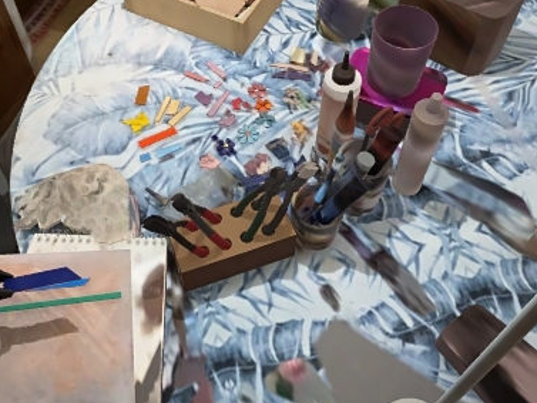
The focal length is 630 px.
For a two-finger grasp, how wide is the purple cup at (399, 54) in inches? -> The span of the purple cup at (399, 54) from edge to edge is 3.8in.
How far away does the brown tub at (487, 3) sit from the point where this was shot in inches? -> The camera's distance to the brown tub at (487, 3) comes out to 42.9in.
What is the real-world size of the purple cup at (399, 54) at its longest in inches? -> The overall length of the purple cup at (399, 54) works out to 6.0in.
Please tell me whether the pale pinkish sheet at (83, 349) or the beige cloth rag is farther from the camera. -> Between the pale pinkish sheet and the beige cloth rag, the one lying at greater depth is the beige cloth rag.
